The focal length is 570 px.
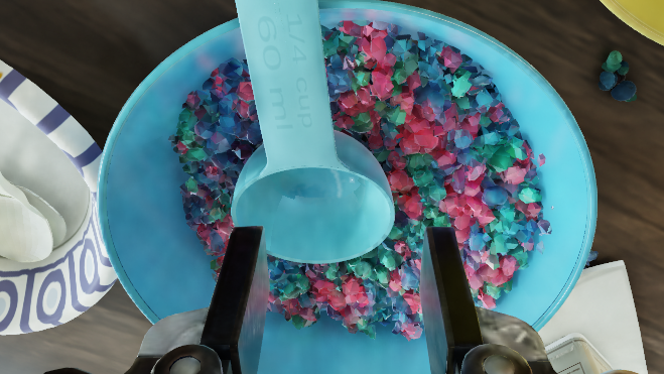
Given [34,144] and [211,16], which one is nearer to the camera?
[211,16]

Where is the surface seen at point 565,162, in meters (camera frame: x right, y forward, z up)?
(0.080, 0.195, 0.008)

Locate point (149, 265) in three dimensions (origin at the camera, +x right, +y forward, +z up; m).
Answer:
(-0.072, 0.229, -0.031)

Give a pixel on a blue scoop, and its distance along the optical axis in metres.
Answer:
[306, 213], 0.247 metres

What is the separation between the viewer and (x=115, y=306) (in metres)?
0.323

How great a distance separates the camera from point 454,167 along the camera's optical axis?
0.216 meters

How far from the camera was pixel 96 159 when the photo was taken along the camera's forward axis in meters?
0.226

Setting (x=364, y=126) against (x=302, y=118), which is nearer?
(x=302, y=118)

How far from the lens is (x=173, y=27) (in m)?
0.233

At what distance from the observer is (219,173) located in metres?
0.227

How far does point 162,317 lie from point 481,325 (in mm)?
157

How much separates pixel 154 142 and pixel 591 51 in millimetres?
177

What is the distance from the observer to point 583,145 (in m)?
0.179

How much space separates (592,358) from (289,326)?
0.163 m

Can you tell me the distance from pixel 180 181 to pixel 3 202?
91mm

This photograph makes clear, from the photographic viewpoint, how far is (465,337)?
0.346 feet

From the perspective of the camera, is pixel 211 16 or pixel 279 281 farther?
pixel 279 281

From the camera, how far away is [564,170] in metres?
0.198
